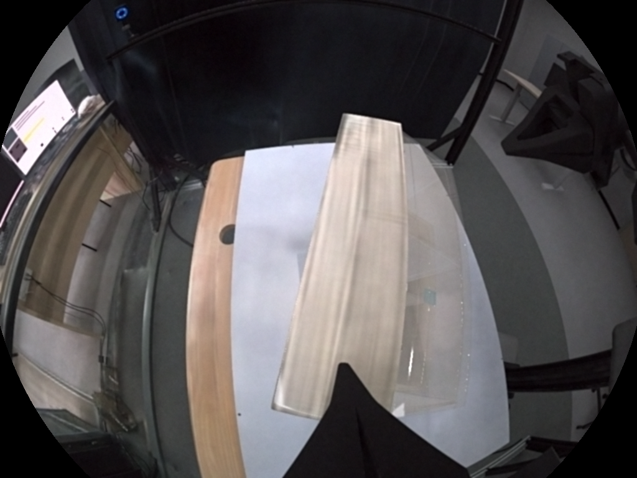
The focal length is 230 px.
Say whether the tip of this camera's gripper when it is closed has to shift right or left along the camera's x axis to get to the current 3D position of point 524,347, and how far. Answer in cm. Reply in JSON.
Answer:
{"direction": "right", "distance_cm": 122.4}

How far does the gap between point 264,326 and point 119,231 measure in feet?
5.48

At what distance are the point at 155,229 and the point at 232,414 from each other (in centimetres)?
139.0

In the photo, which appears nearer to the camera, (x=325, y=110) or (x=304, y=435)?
(x=304, y=435)

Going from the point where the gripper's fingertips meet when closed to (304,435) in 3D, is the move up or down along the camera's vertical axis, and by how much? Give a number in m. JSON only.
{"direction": "down", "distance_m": 0.242}

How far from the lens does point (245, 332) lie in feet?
1.13

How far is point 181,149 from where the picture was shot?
139.4 centimetres

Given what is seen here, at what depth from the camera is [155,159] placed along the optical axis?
109.3cm

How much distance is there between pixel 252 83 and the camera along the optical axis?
1.05m

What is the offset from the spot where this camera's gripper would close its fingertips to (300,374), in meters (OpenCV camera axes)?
(-0.021, 0.008, 0.008)

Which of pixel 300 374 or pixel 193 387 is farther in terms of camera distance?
pixel 193 387

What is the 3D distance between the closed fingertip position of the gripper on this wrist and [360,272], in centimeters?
5.8

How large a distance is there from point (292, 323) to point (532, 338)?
1.66m

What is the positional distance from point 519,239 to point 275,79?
1.94 m

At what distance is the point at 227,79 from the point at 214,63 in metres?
0.14

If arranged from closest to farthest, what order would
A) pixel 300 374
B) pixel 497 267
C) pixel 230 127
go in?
1. pixel 300 374
2. pixel 497 267
3. pixel 230 127

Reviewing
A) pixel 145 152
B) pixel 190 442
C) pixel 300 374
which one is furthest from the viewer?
pixel 145 152

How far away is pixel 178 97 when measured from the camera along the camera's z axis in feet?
3.22

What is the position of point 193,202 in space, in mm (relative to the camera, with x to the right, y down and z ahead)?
(-833, -242, 1342)

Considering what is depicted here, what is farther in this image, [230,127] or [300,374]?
[230,127]

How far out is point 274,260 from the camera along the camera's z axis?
40.8 cm

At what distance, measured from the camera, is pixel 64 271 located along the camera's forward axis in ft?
2.17

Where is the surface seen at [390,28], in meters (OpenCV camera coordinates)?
(0.384, -1.113, 0.796)

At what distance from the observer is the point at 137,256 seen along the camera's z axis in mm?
1144

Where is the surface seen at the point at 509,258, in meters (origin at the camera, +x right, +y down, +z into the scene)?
(1.275, 0.131, 1.143)

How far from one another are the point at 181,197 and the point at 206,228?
3.866 feet

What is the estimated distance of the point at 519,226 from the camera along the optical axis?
4.161ft
